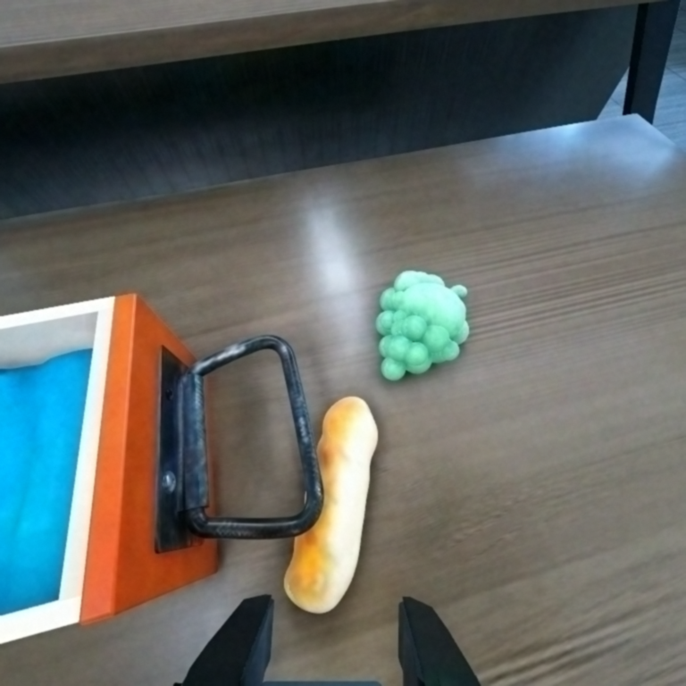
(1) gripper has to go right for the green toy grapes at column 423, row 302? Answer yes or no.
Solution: yes
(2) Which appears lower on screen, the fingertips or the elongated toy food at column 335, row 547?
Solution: The fingertips are lower in the photo.
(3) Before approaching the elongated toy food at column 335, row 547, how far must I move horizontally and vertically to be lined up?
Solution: You'd go 0.001 metres to the left and 0.018 metres up.
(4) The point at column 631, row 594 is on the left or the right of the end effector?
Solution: Confirmed: right.
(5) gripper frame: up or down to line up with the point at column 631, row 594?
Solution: In the gripper's frame, the vertical direction toward the point at column 631, row 594 is down.
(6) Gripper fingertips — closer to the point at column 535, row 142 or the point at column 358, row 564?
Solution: Closest is the point at column 358, row 564.
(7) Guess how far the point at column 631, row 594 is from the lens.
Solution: The point at column 631, row 594 sits about 0.161 metres away.
